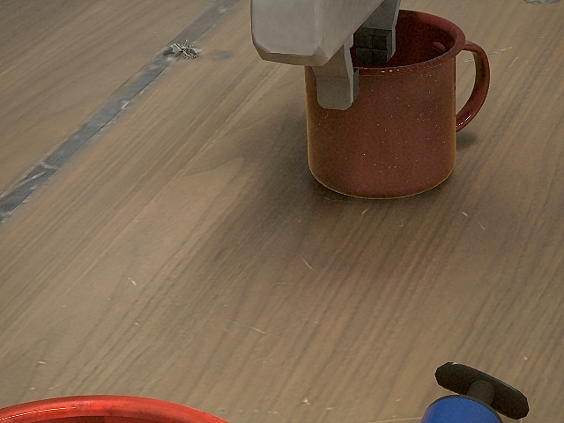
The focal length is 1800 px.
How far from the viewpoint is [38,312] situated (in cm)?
88.2

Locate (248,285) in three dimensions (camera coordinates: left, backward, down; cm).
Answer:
(1.7, -89.7, 3.7)

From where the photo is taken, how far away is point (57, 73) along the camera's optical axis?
115.7cm

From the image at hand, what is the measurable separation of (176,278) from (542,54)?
0.354 meters

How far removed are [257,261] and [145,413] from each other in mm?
229

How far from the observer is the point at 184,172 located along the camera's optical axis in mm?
1017

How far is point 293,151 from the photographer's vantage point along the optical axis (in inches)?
40.77

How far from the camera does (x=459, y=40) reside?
96.1cm

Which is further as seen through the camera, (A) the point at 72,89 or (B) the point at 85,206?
(A) the point at 72,89

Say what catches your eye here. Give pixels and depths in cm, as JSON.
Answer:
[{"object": "blue air pump", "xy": [477, 392], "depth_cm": 75.6}]

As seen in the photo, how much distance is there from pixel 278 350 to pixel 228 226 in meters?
0.130

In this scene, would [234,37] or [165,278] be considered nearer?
[165,278]

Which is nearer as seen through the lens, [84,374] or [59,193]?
[84,374]

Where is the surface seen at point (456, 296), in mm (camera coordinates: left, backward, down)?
(-85, -877, 41)

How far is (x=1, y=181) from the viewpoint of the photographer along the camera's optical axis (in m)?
1.017

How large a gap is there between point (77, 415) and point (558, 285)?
0.283m

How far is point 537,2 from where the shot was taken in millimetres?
1232

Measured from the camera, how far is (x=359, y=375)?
0.816m
